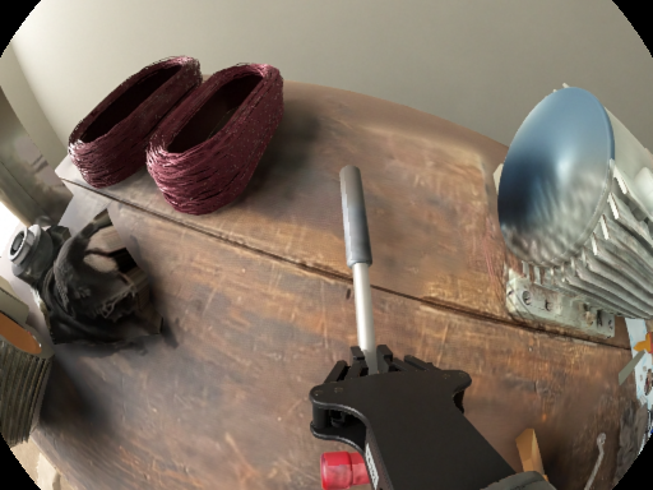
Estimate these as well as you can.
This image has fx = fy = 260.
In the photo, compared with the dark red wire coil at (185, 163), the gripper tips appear lower.
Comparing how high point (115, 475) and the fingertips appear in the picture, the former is lower.
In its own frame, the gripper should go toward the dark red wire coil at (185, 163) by 17.0 cm left and 16.6 cm up.
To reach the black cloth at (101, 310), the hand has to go left.
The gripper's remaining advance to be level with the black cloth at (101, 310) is 0.6 cm.
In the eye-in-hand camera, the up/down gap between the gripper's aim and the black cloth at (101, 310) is 2.3 cm up.
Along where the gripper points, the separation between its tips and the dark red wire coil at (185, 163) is 5.7 cm.
